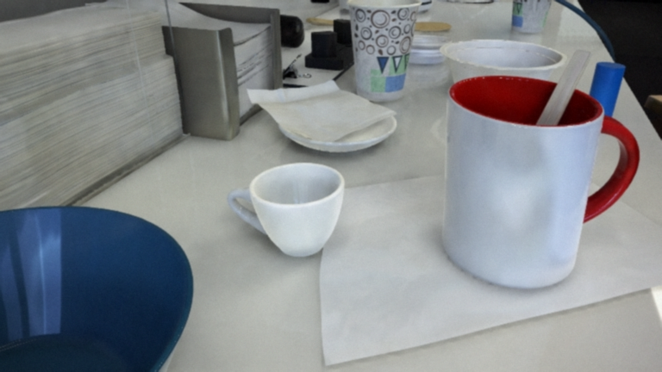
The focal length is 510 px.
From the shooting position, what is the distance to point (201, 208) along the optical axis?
40.6cm

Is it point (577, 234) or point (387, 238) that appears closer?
point (577, 234)

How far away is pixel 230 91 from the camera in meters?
0.508

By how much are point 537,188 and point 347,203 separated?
0.532 feet

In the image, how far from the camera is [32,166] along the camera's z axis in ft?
1.197

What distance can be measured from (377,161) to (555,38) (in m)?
0.673

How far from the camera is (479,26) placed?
3.528 feet

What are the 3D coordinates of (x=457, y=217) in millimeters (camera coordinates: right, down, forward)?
(79, 20, 320)

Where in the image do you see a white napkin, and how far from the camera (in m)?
(327, 114), 0.549 m

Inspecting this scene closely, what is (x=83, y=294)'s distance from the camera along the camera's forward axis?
0.276 metres

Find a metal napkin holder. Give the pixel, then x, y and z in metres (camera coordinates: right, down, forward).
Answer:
(206, 105), at (-0.126, -0.081, 0.515)

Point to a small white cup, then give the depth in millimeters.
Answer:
(276,195), 363 millimeters

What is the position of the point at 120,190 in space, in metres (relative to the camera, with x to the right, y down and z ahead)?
(-0.178, 0.004, 0.431)

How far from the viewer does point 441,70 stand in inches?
30.33

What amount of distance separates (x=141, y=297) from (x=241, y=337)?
0.059 metres

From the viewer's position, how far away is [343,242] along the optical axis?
36.1 cm

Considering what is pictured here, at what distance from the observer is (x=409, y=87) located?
0.693m

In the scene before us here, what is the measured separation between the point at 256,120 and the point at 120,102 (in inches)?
6.77

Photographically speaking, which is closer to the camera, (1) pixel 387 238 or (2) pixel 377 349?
(2) pixel 377 349

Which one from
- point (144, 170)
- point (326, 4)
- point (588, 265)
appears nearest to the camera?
point (588, 265)
